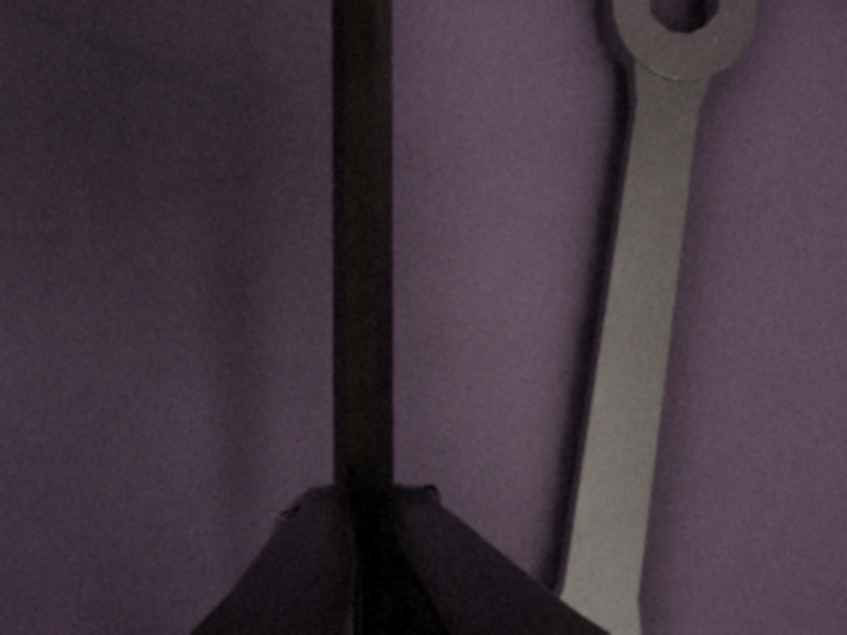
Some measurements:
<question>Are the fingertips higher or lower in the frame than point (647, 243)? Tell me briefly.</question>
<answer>The fingertips are lower in the frame.</answer>
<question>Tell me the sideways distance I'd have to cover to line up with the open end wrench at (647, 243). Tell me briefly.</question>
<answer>Approximately 5.5cm to the right.</answer>
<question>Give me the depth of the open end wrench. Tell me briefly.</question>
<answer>That's 15.6cm.</answer>
